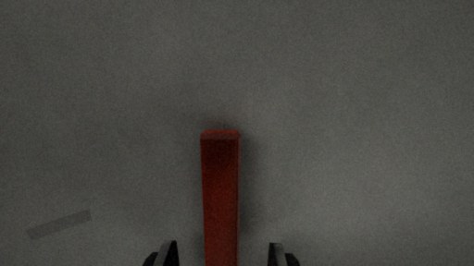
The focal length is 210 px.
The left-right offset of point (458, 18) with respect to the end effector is 4.3 in to the right.
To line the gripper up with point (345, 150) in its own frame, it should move 2.6 in to the right and 2.2 in up.
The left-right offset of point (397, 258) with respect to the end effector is 4.4 in to the right.
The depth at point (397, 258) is 5.4 in.
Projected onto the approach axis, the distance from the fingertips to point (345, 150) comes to 0.5 in.
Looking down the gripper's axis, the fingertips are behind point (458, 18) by 0.5 in.
